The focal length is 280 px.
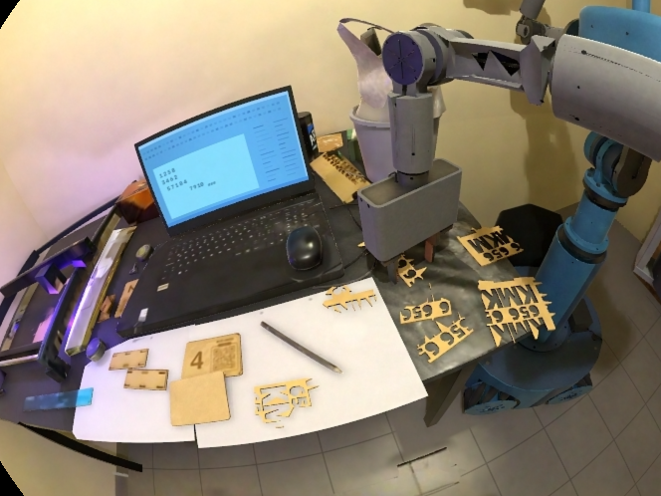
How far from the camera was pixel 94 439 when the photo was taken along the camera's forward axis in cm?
27.1

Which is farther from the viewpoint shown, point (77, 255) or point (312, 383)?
point (77, 255)

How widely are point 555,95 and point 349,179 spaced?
1.763 feet

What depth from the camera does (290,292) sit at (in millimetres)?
437

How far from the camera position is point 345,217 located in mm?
556

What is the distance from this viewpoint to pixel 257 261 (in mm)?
478

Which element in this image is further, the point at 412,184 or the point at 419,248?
the point at 419,248

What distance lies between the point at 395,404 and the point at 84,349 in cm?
60.0

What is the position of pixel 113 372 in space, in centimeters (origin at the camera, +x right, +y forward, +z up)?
(-38.8, 36.7, -22.0)

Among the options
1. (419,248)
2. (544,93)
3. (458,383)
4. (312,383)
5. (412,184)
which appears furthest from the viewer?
(458,383)

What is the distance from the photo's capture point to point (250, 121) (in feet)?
1.714

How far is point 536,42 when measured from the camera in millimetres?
128

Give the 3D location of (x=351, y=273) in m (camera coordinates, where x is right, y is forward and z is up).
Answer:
(0.034, 0.448, -0.040)

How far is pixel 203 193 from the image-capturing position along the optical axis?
570mm

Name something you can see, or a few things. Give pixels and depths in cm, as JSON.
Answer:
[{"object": "white paper sheet", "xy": [117, 420], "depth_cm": 30.0}, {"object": "black mouse", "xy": [299, 256], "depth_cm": 42.4}, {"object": "long tan spiky strip", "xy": [337, 299], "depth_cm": 41.0}, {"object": "black laptop", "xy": [207, 162], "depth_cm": 54.2}]

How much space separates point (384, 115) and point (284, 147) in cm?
21.7

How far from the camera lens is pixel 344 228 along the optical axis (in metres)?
0.532

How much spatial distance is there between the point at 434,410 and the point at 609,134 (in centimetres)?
80.3
